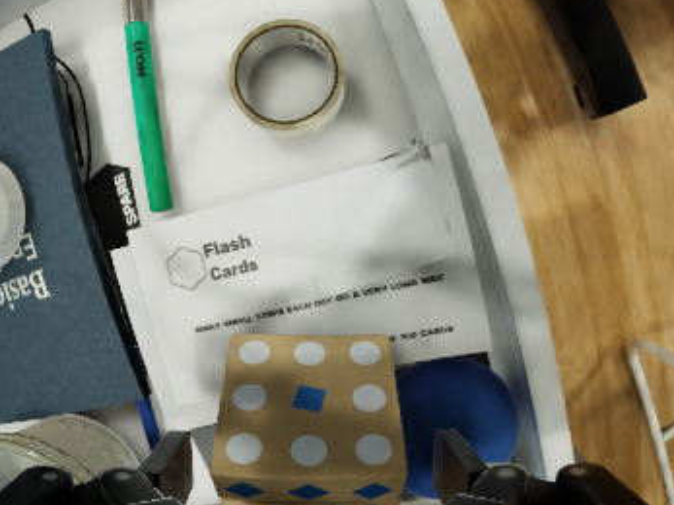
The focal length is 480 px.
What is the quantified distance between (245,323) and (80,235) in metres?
0.081

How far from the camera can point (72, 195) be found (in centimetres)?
18.5

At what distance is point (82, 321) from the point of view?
0.190 metres

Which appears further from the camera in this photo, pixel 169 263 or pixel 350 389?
pixel 169 263

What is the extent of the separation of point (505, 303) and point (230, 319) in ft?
0.341

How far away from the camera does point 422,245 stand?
0.169m

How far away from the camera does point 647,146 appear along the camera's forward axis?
693 mm

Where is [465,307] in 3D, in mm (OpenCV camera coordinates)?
(46, 20, 169)

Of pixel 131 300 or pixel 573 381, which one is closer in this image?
pixel 131 300

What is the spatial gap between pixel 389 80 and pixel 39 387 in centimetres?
21.9

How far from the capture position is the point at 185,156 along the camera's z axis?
21.3 centimetres

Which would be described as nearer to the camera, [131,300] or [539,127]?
[131,300]

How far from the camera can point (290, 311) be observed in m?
0.185

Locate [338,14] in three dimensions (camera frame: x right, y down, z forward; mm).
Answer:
(2, -110, 204)

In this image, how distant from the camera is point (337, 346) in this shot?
164mm

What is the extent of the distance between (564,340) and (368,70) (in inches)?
26.72

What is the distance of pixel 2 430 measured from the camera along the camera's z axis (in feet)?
0.759
